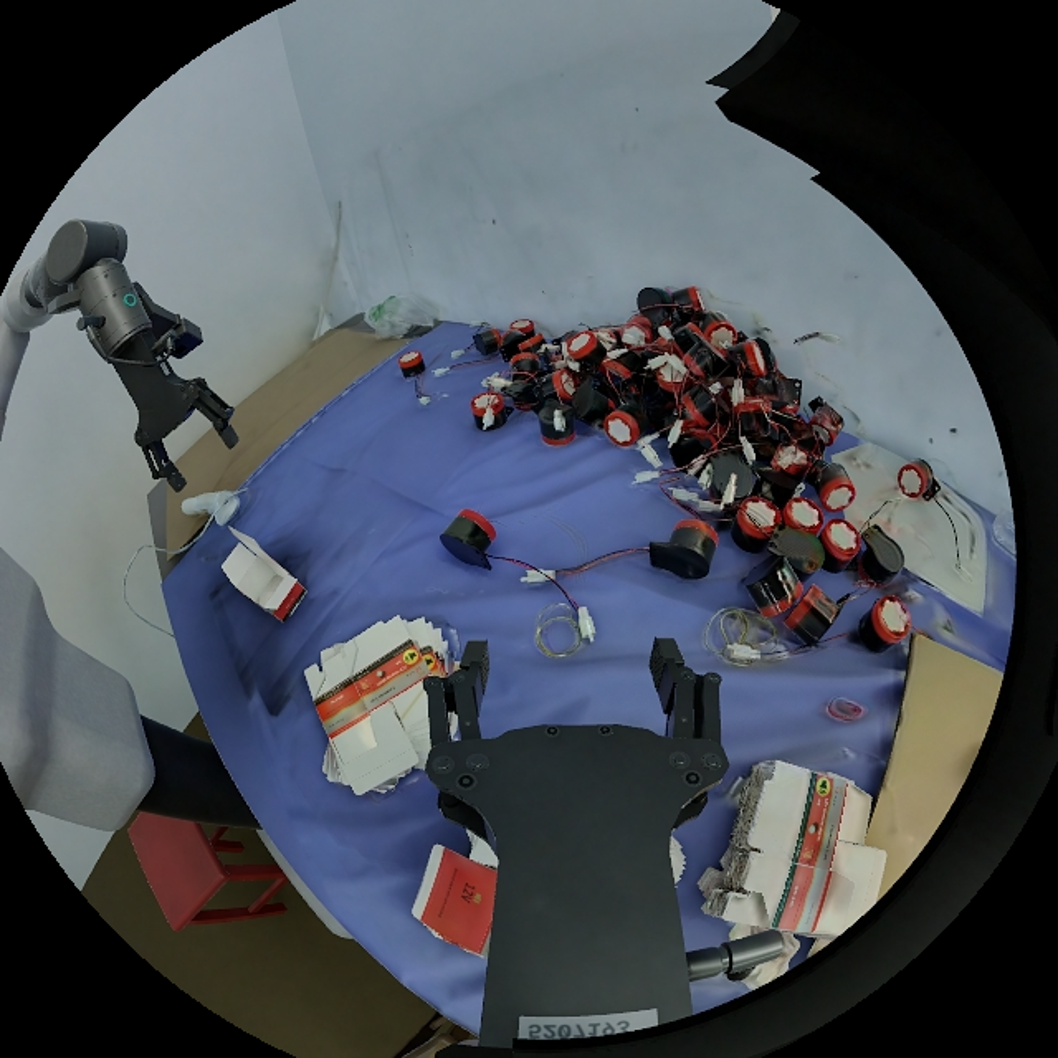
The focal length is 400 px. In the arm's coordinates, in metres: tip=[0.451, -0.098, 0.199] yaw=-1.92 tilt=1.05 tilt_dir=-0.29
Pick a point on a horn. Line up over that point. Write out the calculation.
Horn: at (804, 615)
Spot straight below the gripper: (581, 727)
Offset right in the picture ≈ 0.224 m
Offset up in the picture ≈ 0.073 m
Picture right, in the arm's axes = (cos(yaw), sin(yaw)) = (cos(-1.92), sin(-1.92)) = (-0.342, -0.940)
Picture up, in the arm's axes = (-sin(yaw), cos(yaw)) = (0.940, -0.342)
Move = offset right × picture right + offset up × picture up = 0.224 × (-0.342, -0.940) + 0.073 × (0.940, -0.342) = (-0.008, -0.236) m
Target = tip + move = (0.451, -0.098) + (-0.008, -0.236) = (0.443, -0.334) m
Distance to move = √((-0.008)² + (-0.236)²) = 0.236 m
Lined up to begin with (within 0.02 m)? 0.236 ≥ 0.02, so no
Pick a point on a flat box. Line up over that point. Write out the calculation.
Flat box: at (369, 748)
Spot straight below the gripper: (581, 727)
Offset right in the picture ≈ -0.202 m
Offset up in the picture ≈ -0.035 m
Picture right, in the arm's axes = (cos(yaw), sin(yaw)) = (cos(-1.92), sin(-1.92)) = (-0.342, -0.940)
Picture up, in the arm's axes = (-sin(yaw), cos(yaw)) = (0.940, -0.342)
Move = offset right × picture right + offset up × picture up = -0.202 × (-0.342, -0.940) + (-0.035) × (0.940, -0.342) = (0.036, 0.202) m
Target = tip + move = (0.451, -0.098) + (0.036, 0.202) = (0.487, 0.104) m
Distance to move = √(0.036² + 0.202²) = 0.205 m
Lined up to begin with (within 0.02 m)? 0.205 ≥ 0.02, so no
